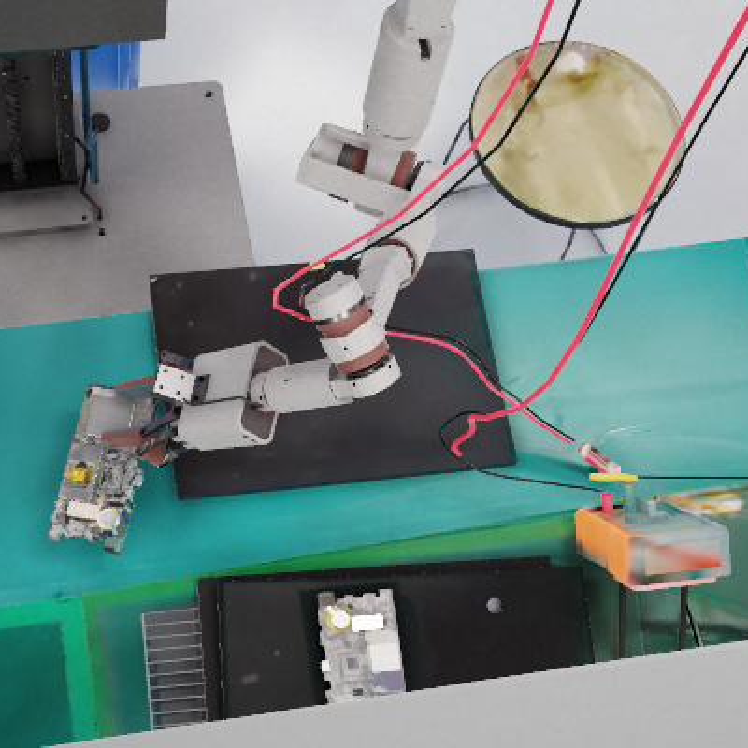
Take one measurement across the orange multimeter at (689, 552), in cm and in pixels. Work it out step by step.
Physical span ~ 10.6 cm
Opposite edges: (617, 579), (729, 538)
Apparent span = sqrt((729 - 617)**2 + (579 - 538)**2) = 119 px
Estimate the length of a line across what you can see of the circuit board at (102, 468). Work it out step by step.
Physical span ~ 7.5 cm
Opposite edges: (67, 459), (143, 479)
Apparent span = sqrt((143 - 67)**2 + (479 - 459)**2) = 79 px
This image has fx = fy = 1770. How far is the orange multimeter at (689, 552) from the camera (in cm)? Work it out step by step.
Distance = focal length * physical span / apparent span = 1770 * 10.6 / 119 = 157.7 cm
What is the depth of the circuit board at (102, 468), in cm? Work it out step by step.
Distance = focal length * physical span / apparent span = 1770 * 7.5 / 79 = 168.0 cm
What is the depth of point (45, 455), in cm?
172.1
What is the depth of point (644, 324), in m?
1.86
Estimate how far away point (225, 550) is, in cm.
169.9
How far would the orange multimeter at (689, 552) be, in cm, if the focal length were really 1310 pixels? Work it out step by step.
Distance = focal length * physical span / apparent span = 1310 * 10.6 / 119 = 116.7 cm
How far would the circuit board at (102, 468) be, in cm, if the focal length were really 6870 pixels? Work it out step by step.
Distance = focal length * physical span / apparent span = 6870 * 7.5 / 79 = 652.2 cm
